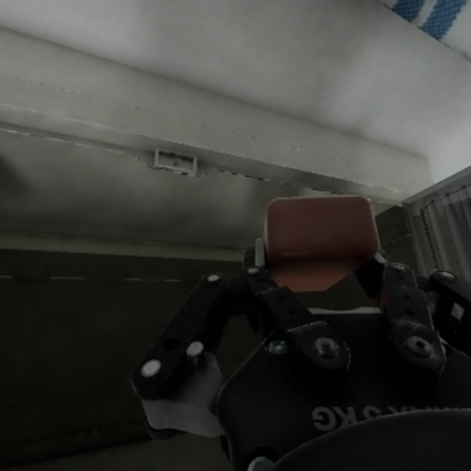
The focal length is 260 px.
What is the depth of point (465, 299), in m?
0.101
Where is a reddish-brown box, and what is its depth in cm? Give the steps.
Location: (303, 234)
Endpoints: (265, 246), (379, 240)
Apparent size = √((379 − 265)² + (246 − 240)²) = 114 px
Actual size ≈ 5.4 cm
Distance = focal length × actual size ÷ apparent size = 260 × 5.4 ÷ 114 = 12.3 cm
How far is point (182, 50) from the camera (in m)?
0.142
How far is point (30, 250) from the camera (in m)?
0.339
